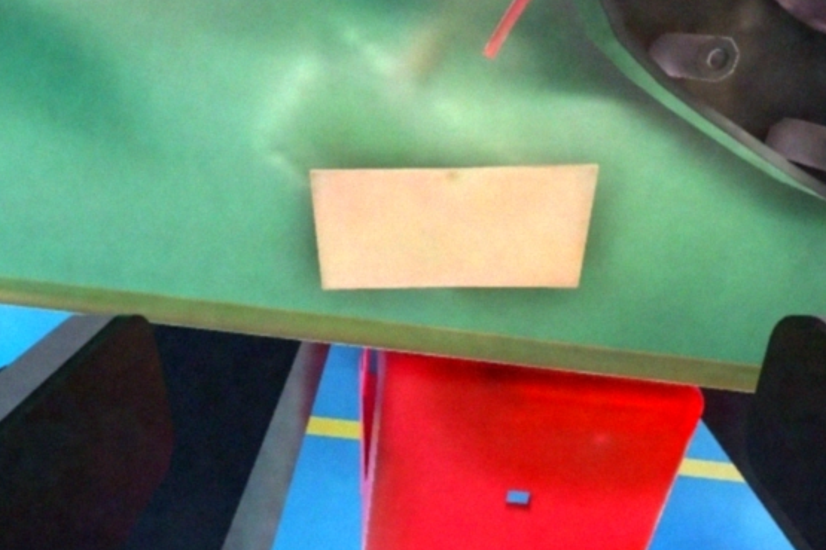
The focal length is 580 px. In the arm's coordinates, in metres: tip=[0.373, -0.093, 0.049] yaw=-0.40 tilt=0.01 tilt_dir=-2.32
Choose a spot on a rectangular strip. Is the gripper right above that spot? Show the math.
Rectangular strip: pixel (407, 213)
Spot straight below the gripper: (446, 254)
Error right in the picture ~ -0.008 m
Error up in the picture ~ 0.009 m
Picture right, in the arm's axes = (cos(yaw), sin(yaw)) = (cos(-0.40), sin(-0.40)) = (0.921, -0.389)
Picture up, in the arm's axes = (-sin(yaw), cos(yaw)) = (0.389, 0.921)
Move = error right * picture right + error up * picture up = -0.008 * (0.921, -0.389) + 0.009 * (0.389, 0.921) = (-0.004, 0.011) m
Goal = tip + move = (0.373, -0.093) + (-0.004, 0.011) = (0.369, -0.082) m
Distance to move = sqrt((-0.004)**2 + 0.011**2) = 0.012 m
Lined up (within 0.02 m)? 0.012 < 0.02, so yes
